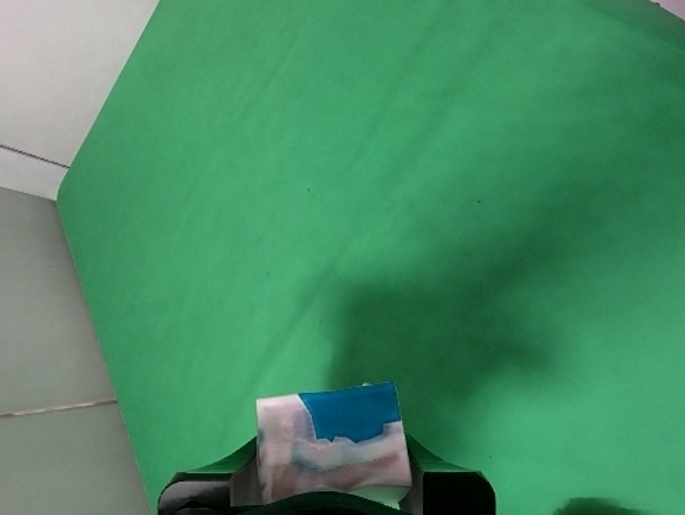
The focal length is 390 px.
the spot at pixel (x=483, y=228) or the spot at pixel (x=201, y=479) nearer to camera
=> the spot at pixel (x=201, y=479)
the spot at pixel (x=347, y=61) or the spot at pixel (x=2, y=120) nearer to camera
=> the spot at pixel (x=347, y=61)
the spot at pixel (x=3, y=474) or the spot at pixel (x=369, y=489) nearer to camera
=> the spot at pixel (x=369, y=489)
